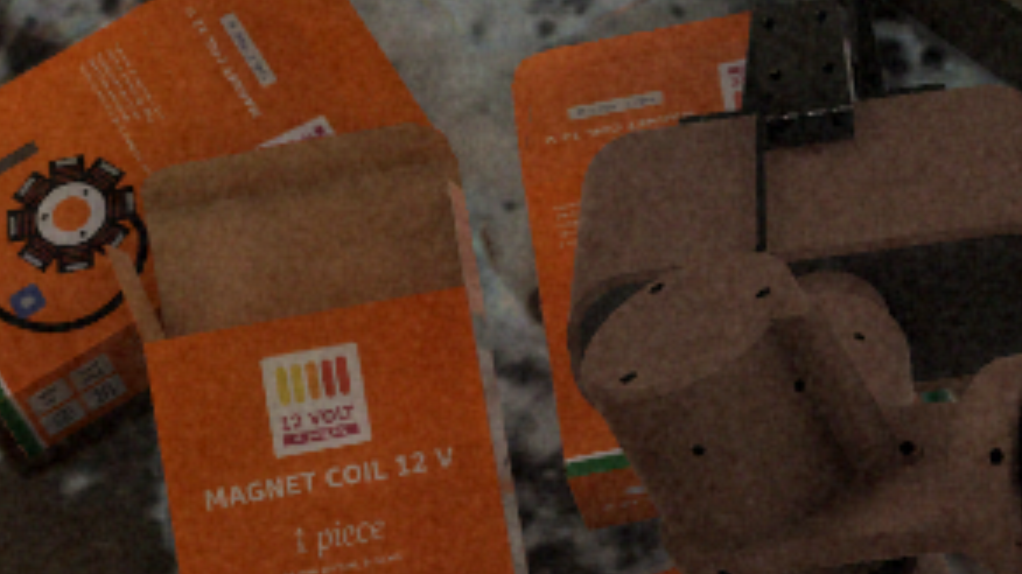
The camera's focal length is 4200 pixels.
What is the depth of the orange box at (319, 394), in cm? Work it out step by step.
Real size ≈ 10.7 cm
Edge pixels: (157, 424), (492, 364)
Apparent size = sqrt((492 - 157)^2 + (424 - 364)^2) = 340 px
Depth = focal length * real size / apparent size = 4200 * 10.7 / 340 = 132.2 cm
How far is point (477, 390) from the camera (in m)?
1.33
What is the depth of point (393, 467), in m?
1.33
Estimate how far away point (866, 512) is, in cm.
104.6
